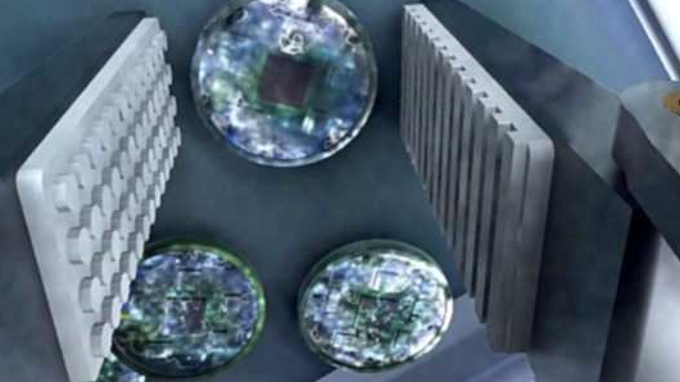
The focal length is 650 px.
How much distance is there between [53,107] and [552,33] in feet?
0.253

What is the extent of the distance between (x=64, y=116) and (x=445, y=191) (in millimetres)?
43

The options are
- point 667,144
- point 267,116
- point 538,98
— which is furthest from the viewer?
point 267,116

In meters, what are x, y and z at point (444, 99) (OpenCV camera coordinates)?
(0.012, -0.011, 0.076)

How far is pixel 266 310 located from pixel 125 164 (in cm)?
6.1

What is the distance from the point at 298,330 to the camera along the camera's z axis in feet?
0.418

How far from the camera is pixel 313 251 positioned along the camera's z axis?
119 millimetres

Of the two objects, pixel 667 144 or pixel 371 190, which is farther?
pixel 371 190

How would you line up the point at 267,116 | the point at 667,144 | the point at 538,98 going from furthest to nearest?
the point at 267,116 > the point at 538,98 > the point at 667,144

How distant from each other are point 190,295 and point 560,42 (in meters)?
0.075

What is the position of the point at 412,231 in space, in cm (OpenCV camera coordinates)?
(1.3, 0.7, 11.9)

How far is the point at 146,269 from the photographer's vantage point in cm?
11.0

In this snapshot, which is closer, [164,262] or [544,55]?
[544,55]

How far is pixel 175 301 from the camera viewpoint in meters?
0.113

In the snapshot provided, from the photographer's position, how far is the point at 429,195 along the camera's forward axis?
0.087 meters

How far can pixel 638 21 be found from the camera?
10.4 cm

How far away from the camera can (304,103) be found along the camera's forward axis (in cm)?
10.1

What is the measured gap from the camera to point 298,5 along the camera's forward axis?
9.4 centimetres

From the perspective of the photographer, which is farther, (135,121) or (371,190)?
(371,190)

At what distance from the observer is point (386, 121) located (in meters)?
0.109

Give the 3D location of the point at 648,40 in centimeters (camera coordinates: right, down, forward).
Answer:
(5.0, -2.4, 10.6)

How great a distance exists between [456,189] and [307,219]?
4.8 centimetres

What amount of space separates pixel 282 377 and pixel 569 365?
0.089 metres
